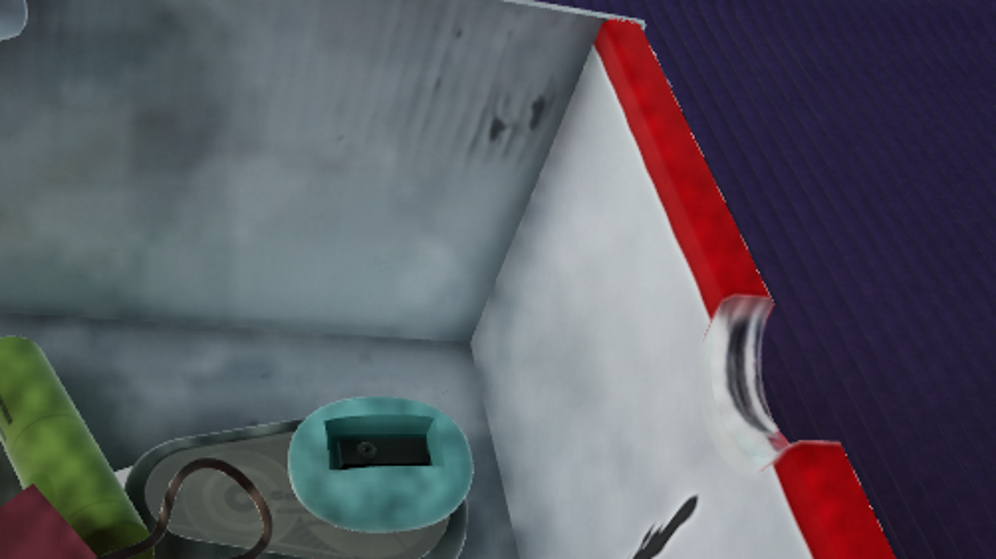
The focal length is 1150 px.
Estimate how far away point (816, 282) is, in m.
0.376
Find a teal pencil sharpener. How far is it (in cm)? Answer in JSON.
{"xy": [421, 452], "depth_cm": 24.6}
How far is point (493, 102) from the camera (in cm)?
26.0
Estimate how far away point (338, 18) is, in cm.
24.3
